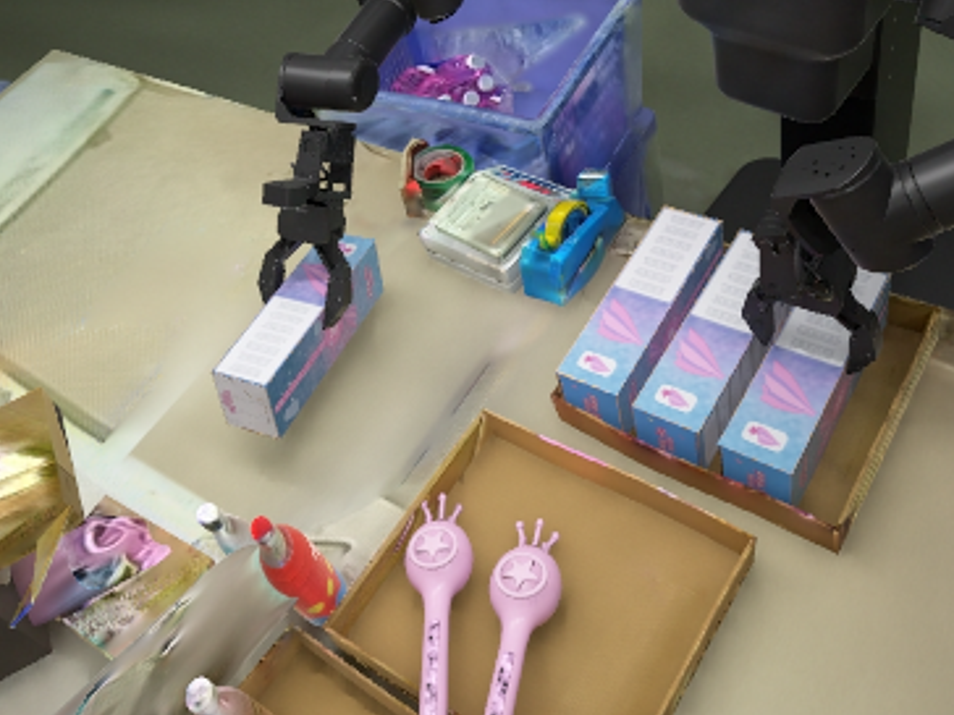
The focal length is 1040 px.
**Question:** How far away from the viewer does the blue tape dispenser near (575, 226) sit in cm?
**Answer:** Close to 151 centimeters.

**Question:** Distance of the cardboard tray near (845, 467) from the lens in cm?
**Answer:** The depth is 123 centimeters.

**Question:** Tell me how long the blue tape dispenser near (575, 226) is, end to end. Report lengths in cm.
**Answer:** Around 21 centimeters long.

